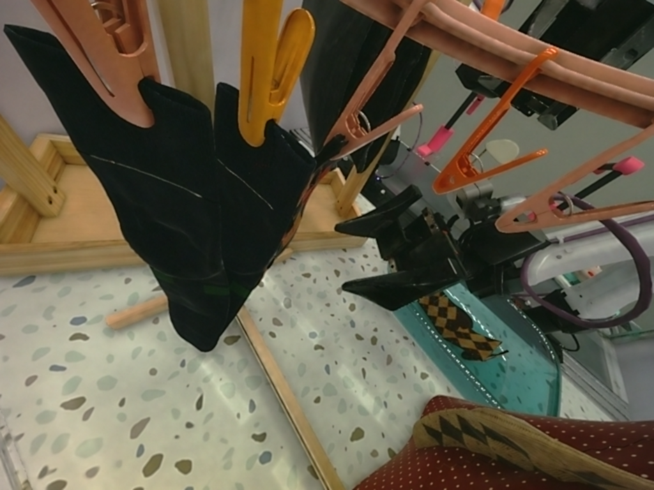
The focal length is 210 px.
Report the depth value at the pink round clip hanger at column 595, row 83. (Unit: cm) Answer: 9.7
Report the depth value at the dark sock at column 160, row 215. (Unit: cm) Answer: 13.0
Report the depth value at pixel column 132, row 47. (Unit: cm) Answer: 7.0
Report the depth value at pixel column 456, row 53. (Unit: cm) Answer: 10.3
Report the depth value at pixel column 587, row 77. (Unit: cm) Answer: 9.7
